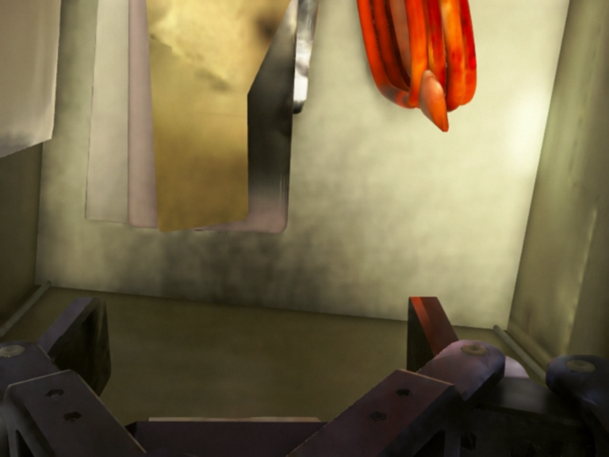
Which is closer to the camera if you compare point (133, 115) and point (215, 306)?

Point (133, 115).

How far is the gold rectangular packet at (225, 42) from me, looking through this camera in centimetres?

34.0 centimeters.

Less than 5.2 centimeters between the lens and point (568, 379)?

Nope.

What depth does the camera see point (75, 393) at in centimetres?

11.6 centimeters.

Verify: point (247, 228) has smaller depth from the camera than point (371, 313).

Yep.

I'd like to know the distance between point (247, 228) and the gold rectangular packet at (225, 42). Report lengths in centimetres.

9.3 centimeters.

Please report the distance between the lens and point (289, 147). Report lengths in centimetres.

36.6 centimeters.

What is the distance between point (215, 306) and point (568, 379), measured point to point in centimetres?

36.4 centimeters.

